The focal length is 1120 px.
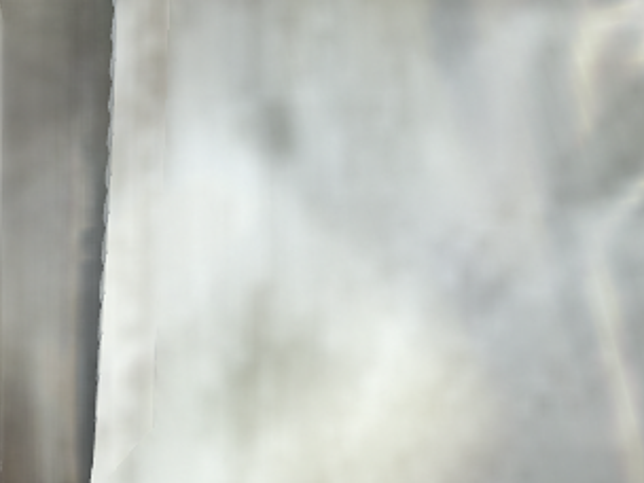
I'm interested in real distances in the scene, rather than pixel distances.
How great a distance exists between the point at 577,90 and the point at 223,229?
0.031m

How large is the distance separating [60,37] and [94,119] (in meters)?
0.010

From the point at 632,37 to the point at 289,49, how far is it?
0.092 ft

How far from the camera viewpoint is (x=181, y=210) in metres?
0.095

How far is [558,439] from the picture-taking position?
0.088 m

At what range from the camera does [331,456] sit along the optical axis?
88 millimetres

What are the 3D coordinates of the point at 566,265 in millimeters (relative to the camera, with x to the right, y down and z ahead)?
(19, 2, 87)

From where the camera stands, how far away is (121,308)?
0.323ft

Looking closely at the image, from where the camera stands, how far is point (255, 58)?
0.306 ft

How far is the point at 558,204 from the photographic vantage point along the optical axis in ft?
0.286

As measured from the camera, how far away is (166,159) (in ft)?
0.317

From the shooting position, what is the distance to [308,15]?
9.2 cm

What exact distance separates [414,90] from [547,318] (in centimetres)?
2.1

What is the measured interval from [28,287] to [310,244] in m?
0.039

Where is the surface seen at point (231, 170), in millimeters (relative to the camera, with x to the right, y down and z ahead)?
(-7, -6, 93)

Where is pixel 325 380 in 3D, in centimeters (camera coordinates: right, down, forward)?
(0.0, 1.1, 8.9)

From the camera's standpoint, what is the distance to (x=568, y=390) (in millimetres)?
87

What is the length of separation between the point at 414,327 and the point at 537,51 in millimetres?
24
